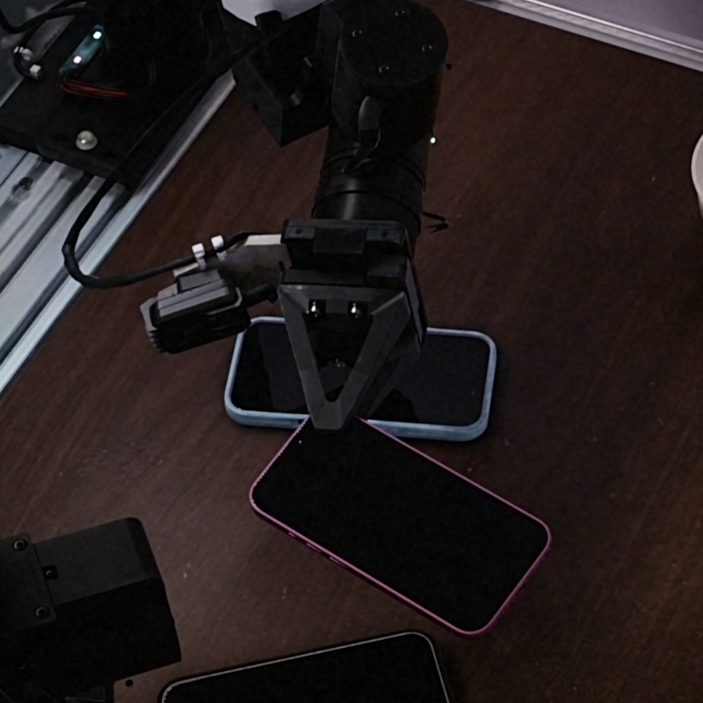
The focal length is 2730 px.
> Looking at this photo, what's the depth of the light blue phone case at column 464, row 431?
~1.54 m
> Where along the depth axis is point column 148, row 597, counting from the camera?
~1.18 m
> From the camera's point of view, which is nearer: point column 548, row 353 or the pink-framed phone at column 387, row 502?
the pink-framed phone at column 387, row 502
> How far from the camera would you say the black slab at column 358, row 640 is?
~1.45 m
